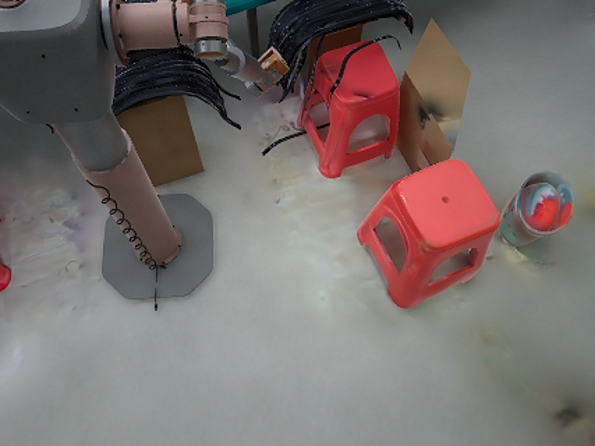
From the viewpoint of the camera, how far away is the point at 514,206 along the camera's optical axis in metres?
2.207

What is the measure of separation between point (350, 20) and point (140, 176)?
1.002 metres

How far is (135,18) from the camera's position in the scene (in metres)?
1.087

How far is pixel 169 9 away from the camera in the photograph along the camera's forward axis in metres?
1.094

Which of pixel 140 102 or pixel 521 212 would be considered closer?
pixel 140 102

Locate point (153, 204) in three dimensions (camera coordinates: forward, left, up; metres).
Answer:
(1.864, 0.512, 0.067)

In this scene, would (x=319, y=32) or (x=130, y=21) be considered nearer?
(x=130, y=21)

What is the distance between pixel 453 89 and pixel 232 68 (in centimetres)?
122.2

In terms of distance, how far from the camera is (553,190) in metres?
2.191

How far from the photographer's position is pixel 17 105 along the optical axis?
1.182 metres

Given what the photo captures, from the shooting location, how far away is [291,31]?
79.55 inches

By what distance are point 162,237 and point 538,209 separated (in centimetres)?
150.7

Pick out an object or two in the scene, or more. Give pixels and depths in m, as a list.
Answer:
- waste basket (541, 191): 2.190 m
- empty red plastic stool (446, 227): 1.834 m

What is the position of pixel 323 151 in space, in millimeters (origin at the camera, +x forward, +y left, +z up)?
(2372, -118, 322)

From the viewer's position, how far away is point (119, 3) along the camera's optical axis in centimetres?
109.8

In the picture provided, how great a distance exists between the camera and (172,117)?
2022 millimetres

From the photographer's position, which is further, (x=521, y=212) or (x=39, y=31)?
(x=521, y=212)

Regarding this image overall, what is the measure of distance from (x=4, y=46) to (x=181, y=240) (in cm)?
134.1
